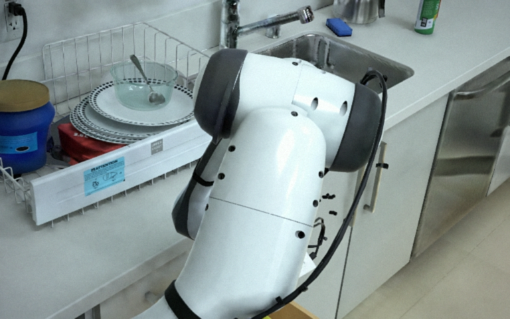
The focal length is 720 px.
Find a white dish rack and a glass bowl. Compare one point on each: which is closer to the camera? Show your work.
White dish rack: pixel (72, 190), depth: about 140.0 cm
Glass bowl: pixel (132, 98), depth: about 163.9 cm
Comparison: 140.0 < 163.9
Answer: white dish rack
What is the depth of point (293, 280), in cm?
69.3
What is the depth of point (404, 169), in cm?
221.9
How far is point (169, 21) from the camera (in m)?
2.033
